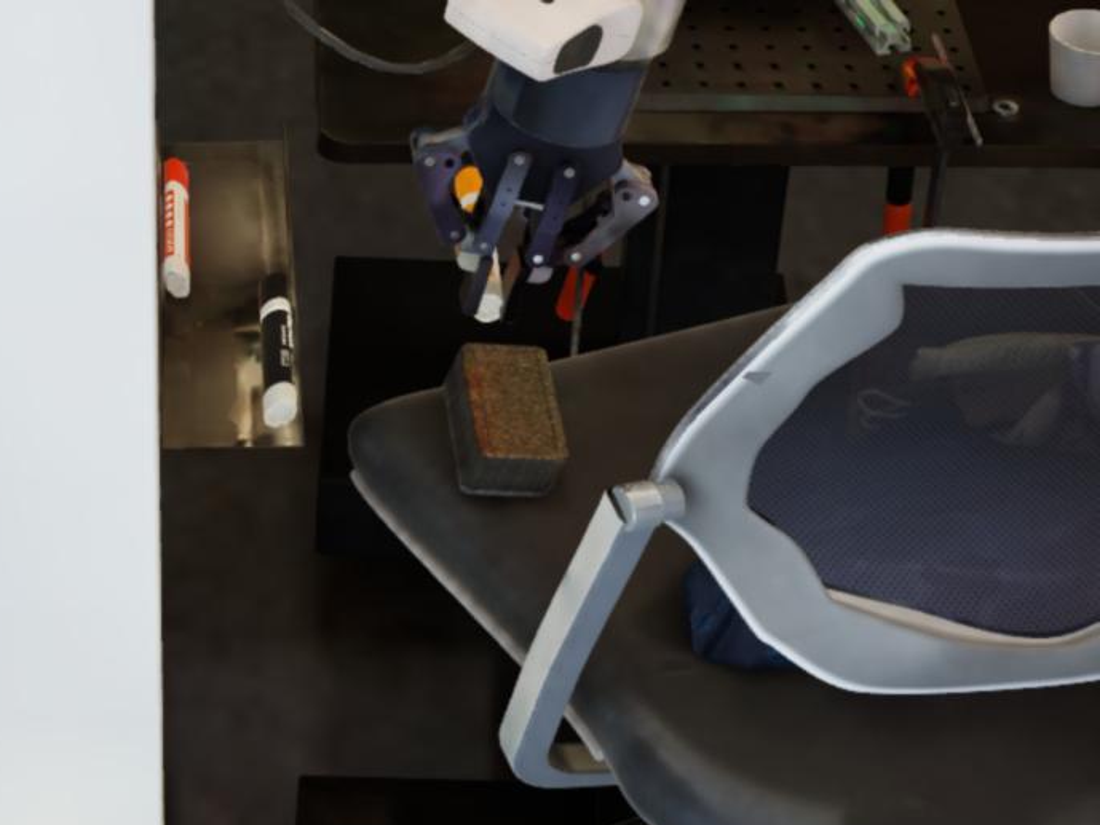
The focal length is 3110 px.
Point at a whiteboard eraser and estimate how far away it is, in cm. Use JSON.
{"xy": [506, 390], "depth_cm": 184.9}
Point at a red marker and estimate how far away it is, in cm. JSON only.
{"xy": [179, 208], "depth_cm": 177.2}
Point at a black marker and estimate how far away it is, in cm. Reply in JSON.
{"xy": [281, 391], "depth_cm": 163.4}
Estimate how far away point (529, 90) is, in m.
1.550
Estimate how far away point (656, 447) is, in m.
1.865
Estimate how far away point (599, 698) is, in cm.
167.7
